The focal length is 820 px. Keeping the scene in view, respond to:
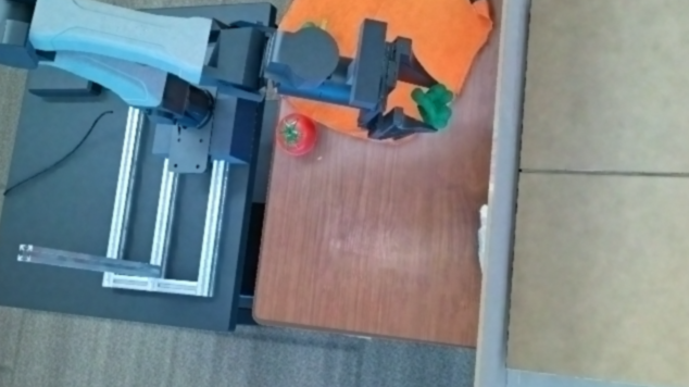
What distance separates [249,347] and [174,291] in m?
0.77

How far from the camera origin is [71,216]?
141.6 cm

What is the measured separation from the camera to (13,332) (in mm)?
2311

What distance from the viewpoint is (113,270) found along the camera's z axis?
1.20 metres

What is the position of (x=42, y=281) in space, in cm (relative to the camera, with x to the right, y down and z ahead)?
(-50.7, 14.6, 141.5)

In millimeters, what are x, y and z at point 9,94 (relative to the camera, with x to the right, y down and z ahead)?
(-996, -297, 2481)

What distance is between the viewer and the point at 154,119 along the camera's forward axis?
3.873ft

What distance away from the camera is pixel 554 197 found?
104.0 centimetres

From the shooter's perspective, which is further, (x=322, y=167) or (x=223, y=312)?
(x=223, y=312)

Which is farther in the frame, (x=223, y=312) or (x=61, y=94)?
(x=61, y=94)

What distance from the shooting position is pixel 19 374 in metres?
2.28

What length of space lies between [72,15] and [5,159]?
5.644ft

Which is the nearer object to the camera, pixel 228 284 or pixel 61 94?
pixel 228 284

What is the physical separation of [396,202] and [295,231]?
0.15m

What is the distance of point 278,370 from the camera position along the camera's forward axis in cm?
197.6

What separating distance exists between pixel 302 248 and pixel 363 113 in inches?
10.73

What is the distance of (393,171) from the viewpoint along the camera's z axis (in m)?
1.12
